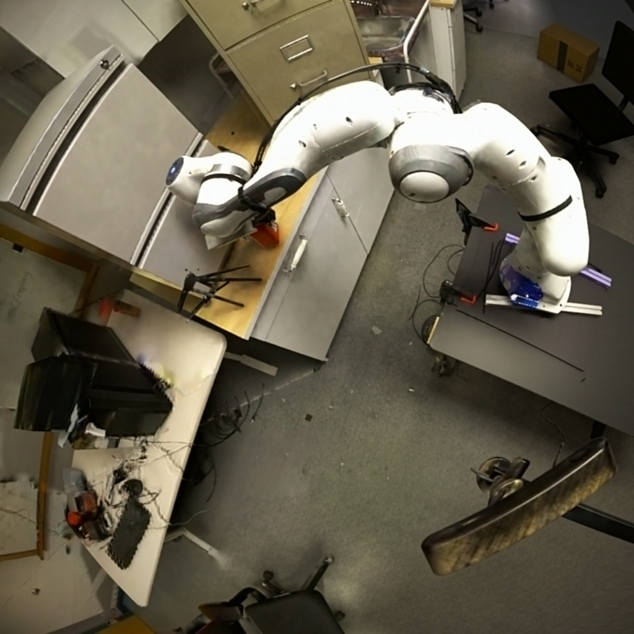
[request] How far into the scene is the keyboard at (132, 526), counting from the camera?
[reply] About 1117 mm
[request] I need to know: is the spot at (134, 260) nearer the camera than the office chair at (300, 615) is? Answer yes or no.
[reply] Yes
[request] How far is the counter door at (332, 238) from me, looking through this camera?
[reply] About 1280 mm
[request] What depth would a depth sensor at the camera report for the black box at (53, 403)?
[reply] About 741 mm
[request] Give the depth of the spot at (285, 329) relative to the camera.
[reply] About 1190 mm
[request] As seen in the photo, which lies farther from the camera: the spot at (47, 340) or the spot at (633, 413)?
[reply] The spot at (47, 340)
